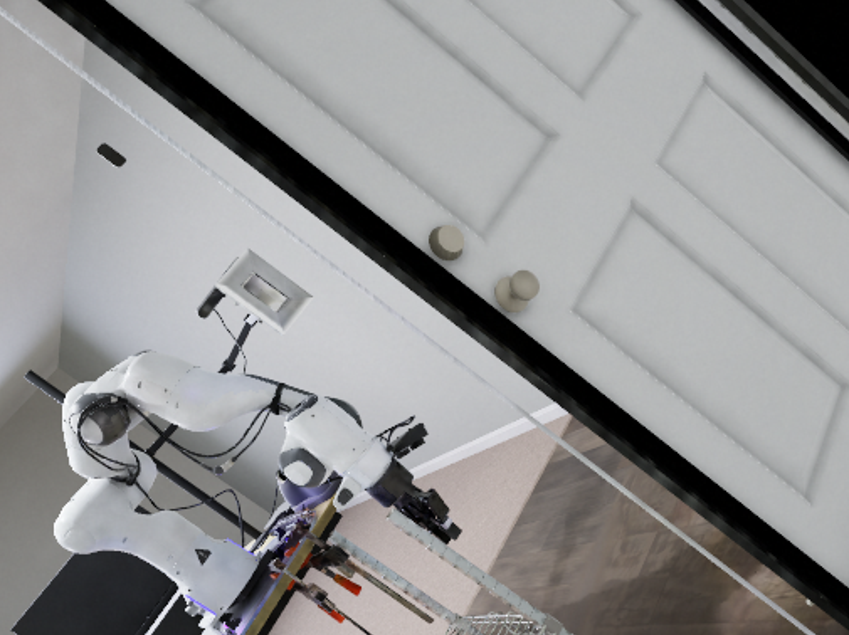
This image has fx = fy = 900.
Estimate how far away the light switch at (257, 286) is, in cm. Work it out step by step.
True size ≈ 12.2 cm
Edges: (231, 267), (297, 316)
Apparent size = √((297 − 231)² + (316 − 267)²) = 82 px
Distance = focal length × true size / apparent size = 900 × 12.2 / 82 = 133.9 cm
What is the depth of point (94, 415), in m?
1.583
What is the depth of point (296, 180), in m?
1.385
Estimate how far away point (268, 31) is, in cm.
145.4
